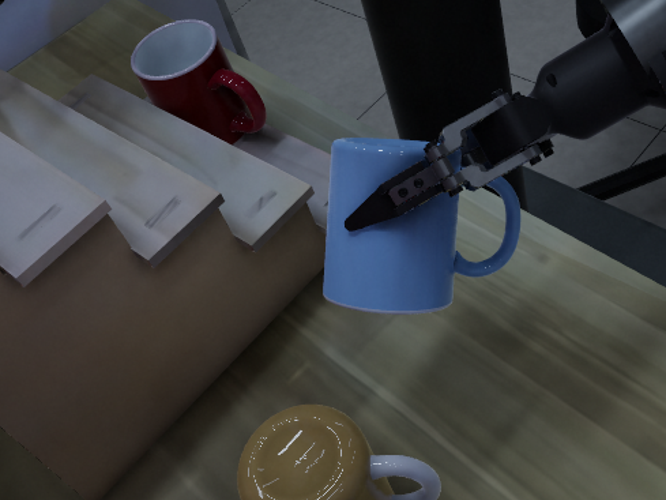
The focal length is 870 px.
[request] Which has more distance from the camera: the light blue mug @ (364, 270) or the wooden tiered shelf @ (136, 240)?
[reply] the wooden tiered shelf
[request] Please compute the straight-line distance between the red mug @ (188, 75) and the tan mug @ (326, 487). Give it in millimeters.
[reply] roughly 383mm
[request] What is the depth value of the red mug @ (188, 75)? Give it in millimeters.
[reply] roughly 744mm
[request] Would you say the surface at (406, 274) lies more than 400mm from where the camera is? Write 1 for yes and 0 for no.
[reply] 1
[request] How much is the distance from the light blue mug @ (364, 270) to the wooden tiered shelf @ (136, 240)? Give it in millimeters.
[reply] roughly 179mm
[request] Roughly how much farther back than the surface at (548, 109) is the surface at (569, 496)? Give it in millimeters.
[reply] roughly 120mm
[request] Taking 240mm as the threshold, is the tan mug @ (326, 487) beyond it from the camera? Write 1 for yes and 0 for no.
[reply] 1
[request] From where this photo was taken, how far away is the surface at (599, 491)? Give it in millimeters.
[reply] roughly 576mm
